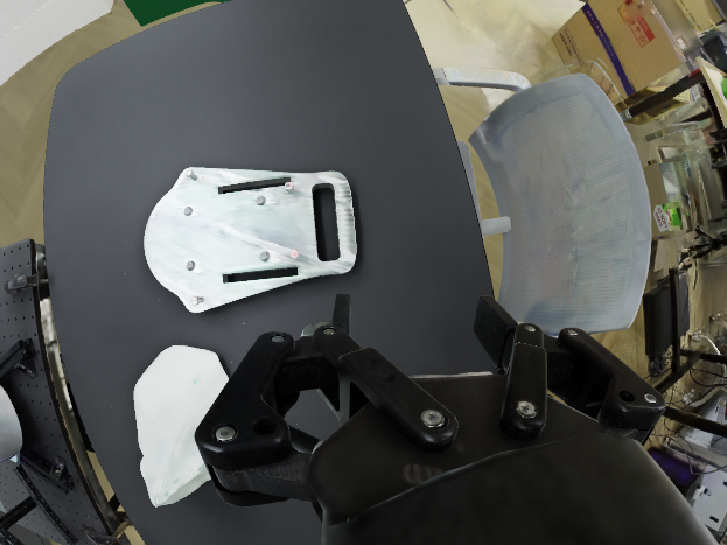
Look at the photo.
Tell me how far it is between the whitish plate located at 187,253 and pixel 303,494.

About 373 mm

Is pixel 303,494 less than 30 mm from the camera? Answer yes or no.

No

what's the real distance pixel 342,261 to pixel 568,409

About 327 mm

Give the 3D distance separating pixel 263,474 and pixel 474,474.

About 53 mm

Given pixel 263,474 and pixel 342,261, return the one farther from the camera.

Pixel 342,261

